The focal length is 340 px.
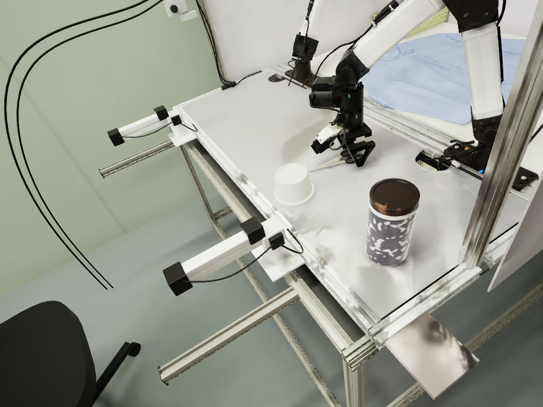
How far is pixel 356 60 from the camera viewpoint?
0.72 meters

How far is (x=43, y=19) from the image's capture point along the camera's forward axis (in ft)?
4.40

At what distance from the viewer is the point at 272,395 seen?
4.099 ft

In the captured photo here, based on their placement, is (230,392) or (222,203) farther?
(222,203)

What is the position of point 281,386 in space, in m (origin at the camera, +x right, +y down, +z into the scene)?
(0.039, 0.687, 1.266)

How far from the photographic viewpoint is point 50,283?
1867mm

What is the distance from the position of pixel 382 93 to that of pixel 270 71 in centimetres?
53.7

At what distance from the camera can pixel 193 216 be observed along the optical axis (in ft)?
6.74

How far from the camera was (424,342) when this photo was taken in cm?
55.3

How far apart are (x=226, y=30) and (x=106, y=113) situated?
731 mm

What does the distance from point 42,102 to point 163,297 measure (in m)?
1.04

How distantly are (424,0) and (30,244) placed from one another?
2.04 meters

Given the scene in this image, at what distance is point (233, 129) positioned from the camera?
1178mm

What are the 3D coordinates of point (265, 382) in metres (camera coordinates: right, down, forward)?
(-0.021, 0.684, 1.286)

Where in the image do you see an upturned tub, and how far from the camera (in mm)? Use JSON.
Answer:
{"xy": [291, 194], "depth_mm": 820}

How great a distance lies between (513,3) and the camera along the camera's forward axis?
1.32m

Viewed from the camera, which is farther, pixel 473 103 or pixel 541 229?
pixel 473 103

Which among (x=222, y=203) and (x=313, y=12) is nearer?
(x=313, y=12)
